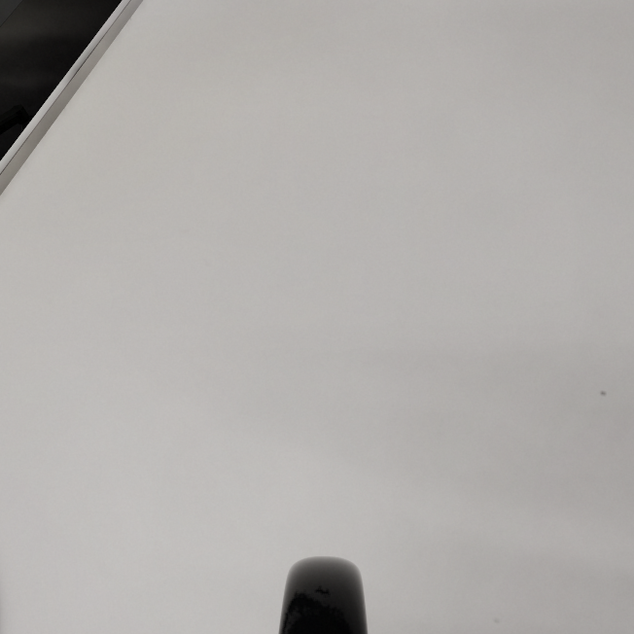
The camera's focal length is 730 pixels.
camera depth of pixel (148, 528) (mm) ... 312
range to pixel (473, 461) (mm) ... 302
pixel (290, 155) depth (from camera) (mm) ... 433
pixel (264, 165) vs pixel (623, 501) nearer camera ... pixel (623, 501)
how much farther pixel (322, 121) is than pixel (540, 449) (mm) ... 146
